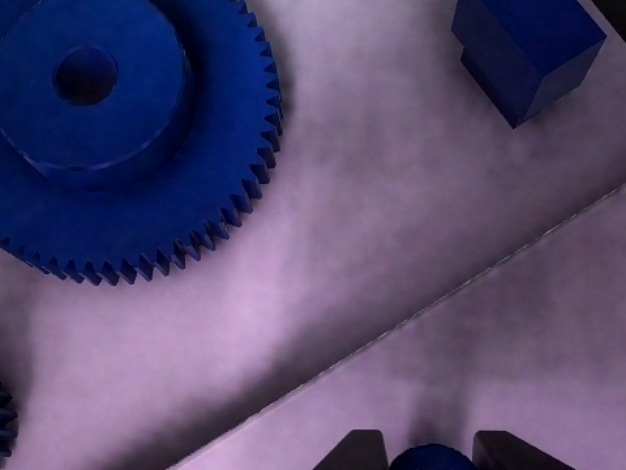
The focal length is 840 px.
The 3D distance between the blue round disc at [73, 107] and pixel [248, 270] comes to 40 millimetres.
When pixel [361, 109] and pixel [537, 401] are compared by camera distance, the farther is pixel [361, 109].
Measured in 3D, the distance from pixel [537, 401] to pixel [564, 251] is 24 millimetres.
